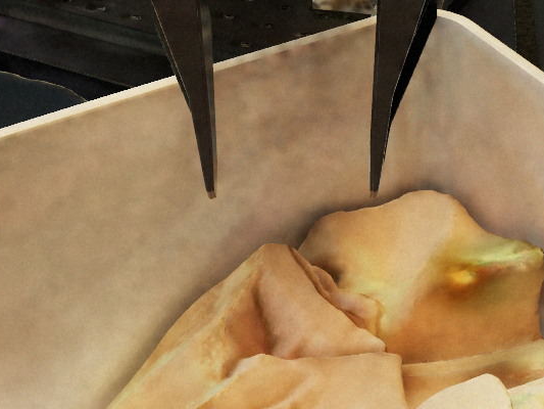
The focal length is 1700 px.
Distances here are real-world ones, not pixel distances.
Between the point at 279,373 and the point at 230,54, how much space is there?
1.187 ft

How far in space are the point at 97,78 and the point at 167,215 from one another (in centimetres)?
30.8

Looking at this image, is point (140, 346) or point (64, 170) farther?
point (140, 346)

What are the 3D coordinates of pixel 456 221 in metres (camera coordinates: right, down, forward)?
(0.080, 0.007, 0.735)

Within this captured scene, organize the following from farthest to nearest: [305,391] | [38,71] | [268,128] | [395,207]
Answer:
[38,71] → [395,207] → [268,128] → [305,391]

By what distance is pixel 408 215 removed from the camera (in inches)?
29.78

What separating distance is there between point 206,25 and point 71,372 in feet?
0.629

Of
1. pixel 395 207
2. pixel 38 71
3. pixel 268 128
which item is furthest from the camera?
pixel 38 71

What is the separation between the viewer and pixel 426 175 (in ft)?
2.513

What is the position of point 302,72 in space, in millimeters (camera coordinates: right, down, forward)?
(13, -55, 709)

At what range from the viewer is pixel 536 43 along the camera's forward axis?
1024mm

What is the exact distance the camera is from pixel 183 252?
72.4 cm

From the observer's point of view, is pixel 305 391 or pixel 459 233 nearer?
pixel 305 391

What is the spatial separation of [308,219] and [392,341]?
0.246 feet

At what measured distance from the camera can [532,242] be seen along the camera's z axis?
713 millimetres

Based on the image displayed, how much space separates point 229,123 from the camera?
0.702m

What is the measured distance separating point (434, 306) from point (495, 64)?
103mm

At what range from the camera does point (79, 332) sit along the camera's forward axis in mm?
717

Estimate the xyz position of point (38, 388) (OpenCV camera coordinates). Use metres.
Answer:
(-0.099, 0.078, 0.720)

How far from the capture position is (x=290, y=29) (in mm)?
1018

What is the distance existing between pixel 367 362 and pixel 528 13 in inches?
17.19

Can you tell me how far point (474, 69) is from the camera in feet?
2.348

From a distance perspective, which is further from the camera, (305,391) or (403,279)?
(403,279)
